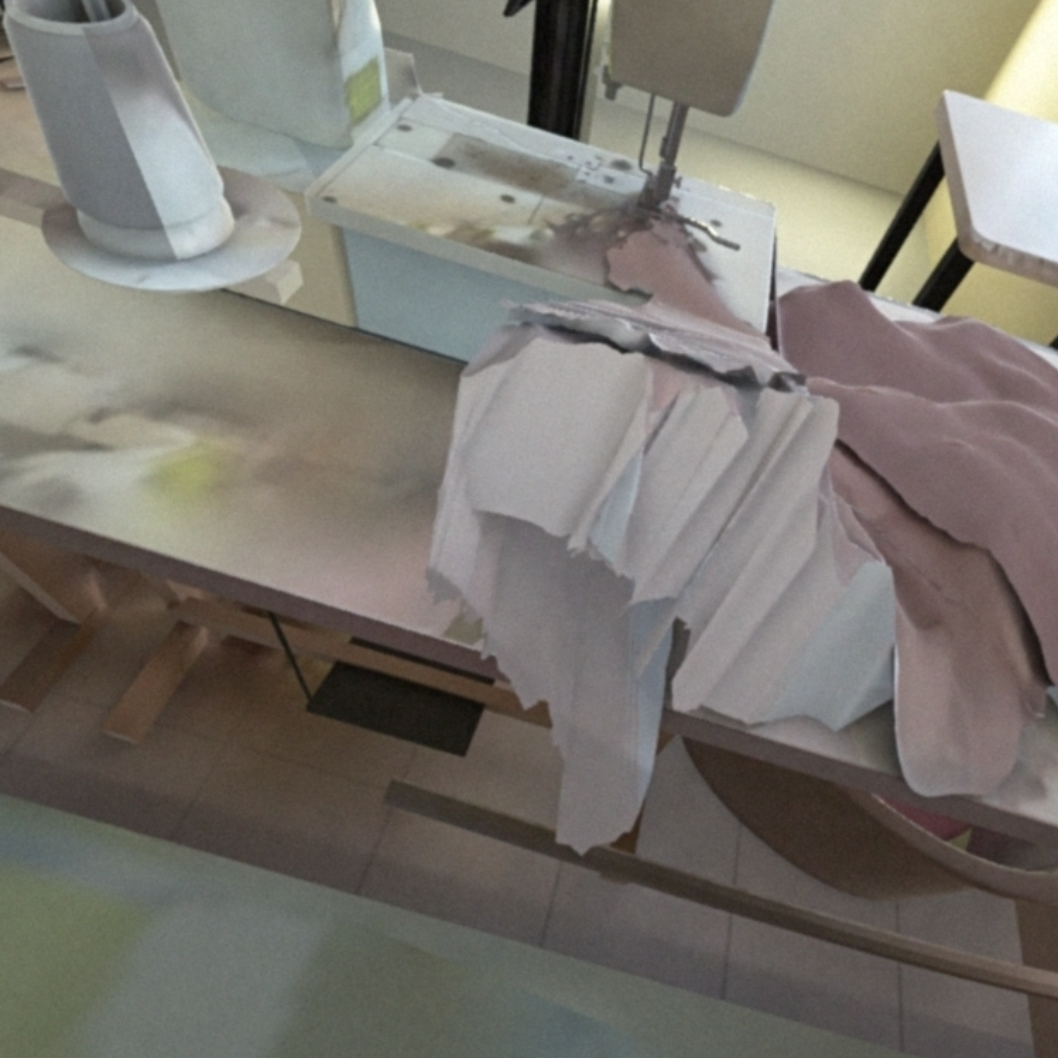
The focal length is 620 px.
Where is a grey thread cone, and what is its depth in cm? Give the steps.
Pixel: (91, 102)
Opposite edges: (48, 148), (179, 88)
Size in the image = √((179 − 48)² + (148 − 88)²) = 144 px
True size ≈ 4.4 cm
Depth = focal length × true size ÷ size in the image = 620 × 4.4 ÷ 144 = 18.9 cm
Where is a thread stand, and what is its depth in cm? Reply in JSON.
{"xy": [9, 192], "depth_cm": 23.8}
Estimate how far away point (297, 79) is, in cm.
41.2
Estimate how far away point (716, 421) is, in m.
0.244
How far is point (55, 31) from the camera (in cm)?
17.0
